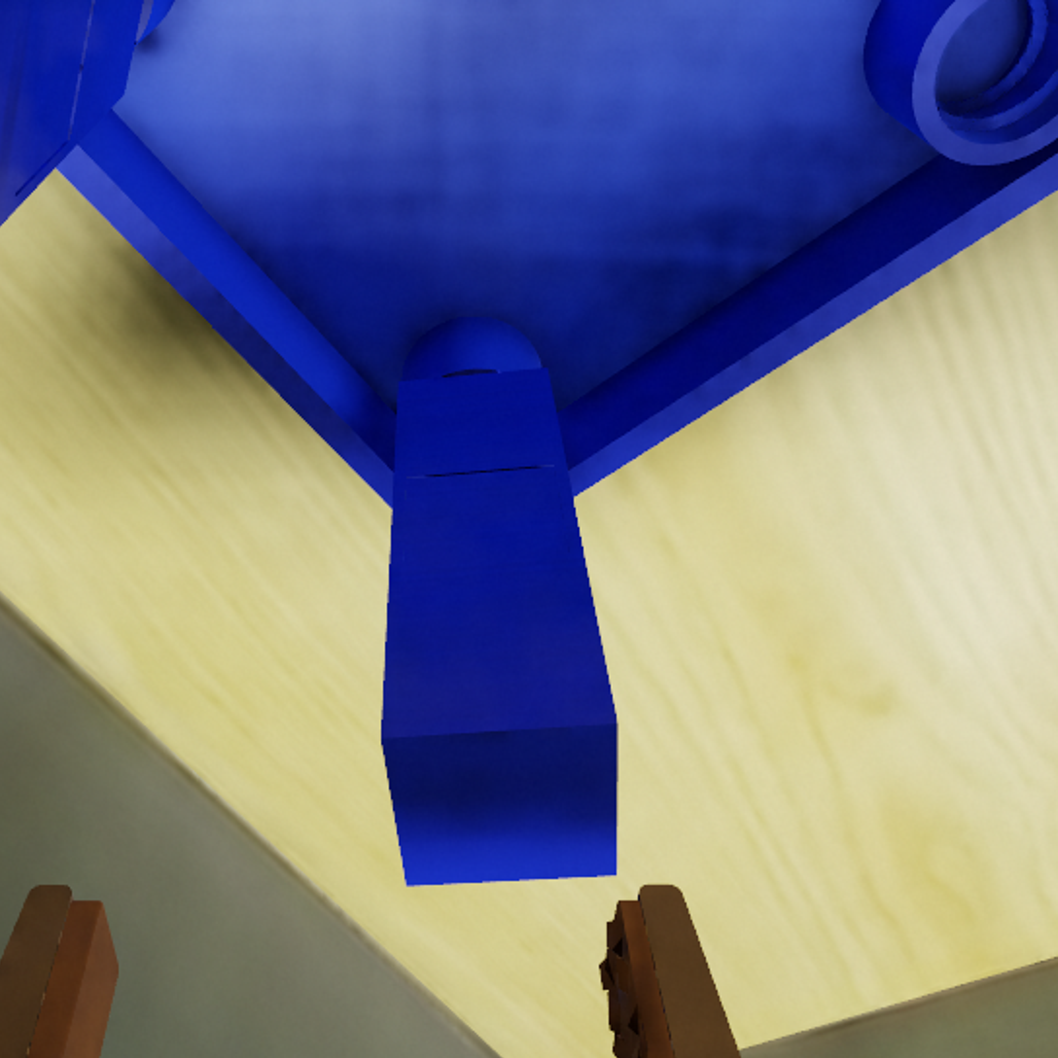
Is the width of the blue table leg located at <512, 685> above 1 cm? Yes.
